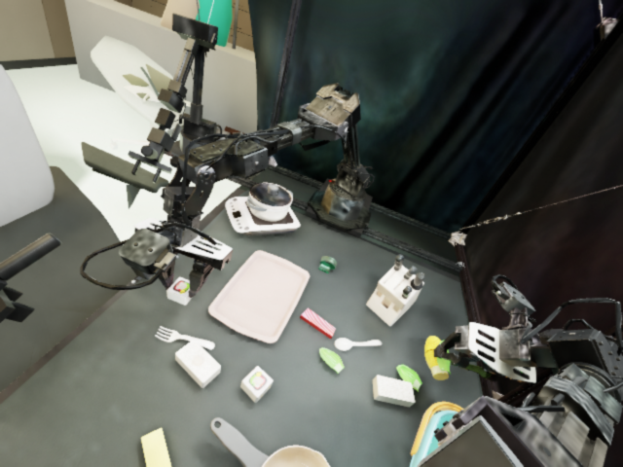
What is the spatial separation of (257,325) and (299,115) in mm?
419

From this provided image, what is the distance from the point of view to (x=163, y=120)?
0.741m

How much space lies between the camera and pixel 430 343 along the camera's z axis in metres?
0.554

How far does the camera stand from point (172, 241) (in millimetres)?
411

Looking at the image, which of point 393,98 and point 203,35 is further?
point 393,98

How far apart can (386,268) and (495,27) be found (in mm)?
658

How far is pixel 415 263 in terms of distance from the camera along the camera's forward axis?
88.4 centimetres

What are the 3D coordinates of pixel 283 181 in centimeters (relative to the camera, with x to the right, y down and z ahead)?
(-10.0, -18.8, 105.6)

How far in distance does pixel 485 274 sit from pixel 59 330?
1.079 m

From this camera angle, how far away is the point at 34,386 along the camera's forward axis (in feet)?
1.363

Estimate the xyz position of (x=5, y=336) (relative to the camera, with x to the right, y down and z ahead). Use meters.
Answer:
(-0.676, 0.227, 0.646)

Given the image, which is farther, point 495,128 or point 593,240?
point 495,128

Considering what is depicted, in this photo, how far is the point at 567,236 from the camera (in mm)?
578

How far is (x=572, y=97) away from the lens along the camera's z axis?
2.420 ft

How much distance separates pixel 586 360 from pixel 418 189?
0.758m

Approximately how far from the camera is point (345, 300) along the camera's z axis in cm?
69.7

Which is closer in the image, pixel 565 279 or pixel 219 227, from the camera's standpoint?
pixel 565 279

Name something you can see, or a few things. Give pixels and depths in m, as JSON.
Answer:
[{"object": "white knife block", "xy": [387, 304], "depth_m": 0.676}, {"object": "white sushi slice", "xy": [180, 287], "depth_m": 0.522}, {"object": "pink rectangular board", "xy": [259, 302], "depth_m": 0.625}, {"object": "white induction cooker", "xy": [238, 220], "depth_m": 0.775}]
